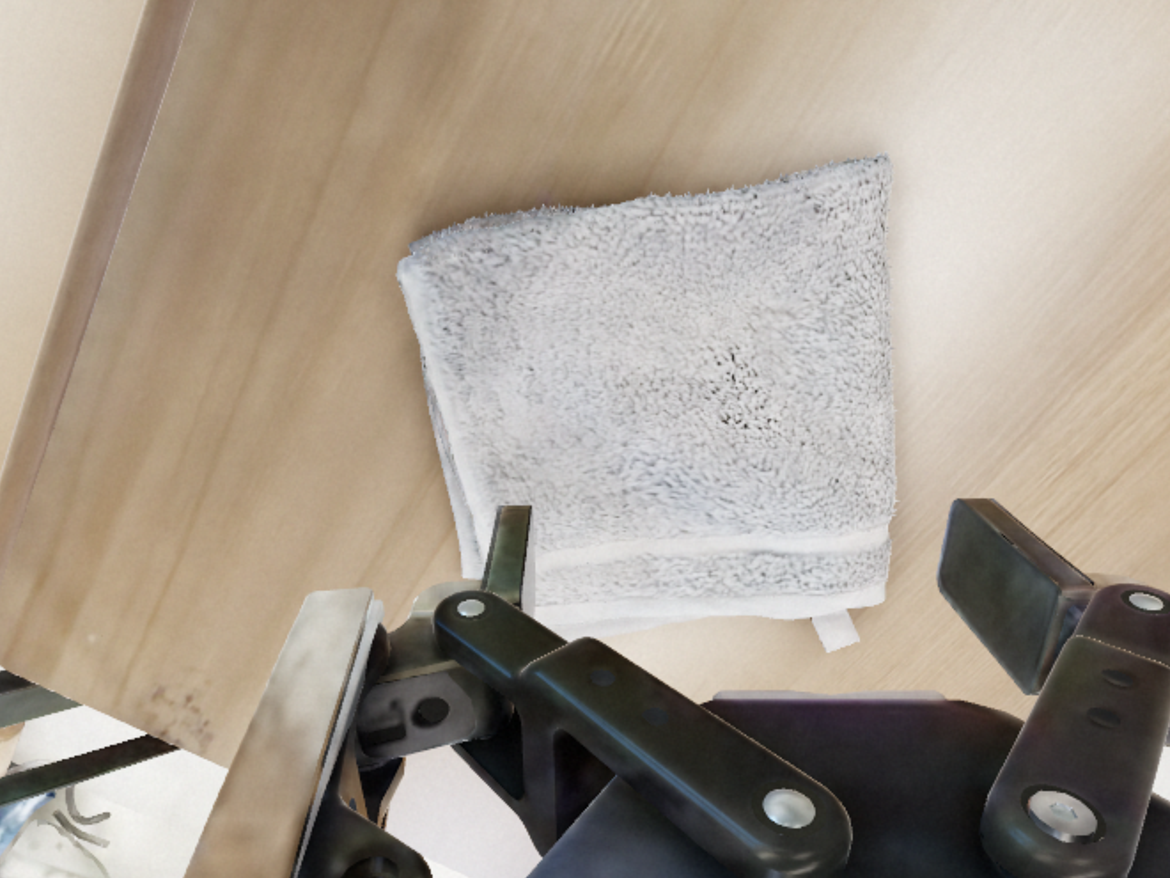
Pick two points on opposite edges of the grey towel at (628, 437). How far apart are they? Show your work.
True size ≈ 17.1 cm
Endpoints: (441, 466), (893, 396)
Size in the image = √((893 − 441)² + (466 − 396)²) = 457 px
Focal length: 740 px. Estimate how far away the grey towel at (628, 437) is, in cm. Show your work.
Depth = focal length × true size ÷ size in the image = 740 × 17.1 ÷ 457 = 27.7 cm
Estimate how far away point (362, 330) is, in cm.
28.8
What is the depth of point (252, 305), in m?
0.286
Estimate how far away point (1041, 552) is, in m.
0.127
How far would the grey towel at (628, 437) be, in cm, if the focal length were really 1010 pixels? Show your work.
Depth = focal length × true size ÷ size in the image = 1010 × 17.1 ÷ 457 = 37.8 cm
